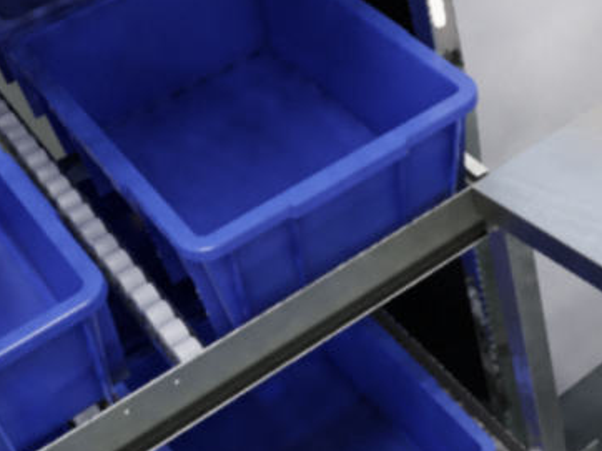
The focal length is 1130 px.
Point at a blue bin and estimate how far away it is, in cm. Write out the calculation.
Position in the image: (213, 133)
Edges: (101, 196), (390, 18)
Span in the image = √((390 - 101)² + (196 - 18)²) = 339 px
Physical span ≈ 41.3 cm
Distance = focal length × physical span / span in the image = 1130 × 41.3 / 339 = 137.7 cm
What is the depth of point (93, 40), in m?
1.39
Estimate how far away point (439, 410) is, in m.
1.52
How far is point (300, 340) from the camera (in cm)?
124.3
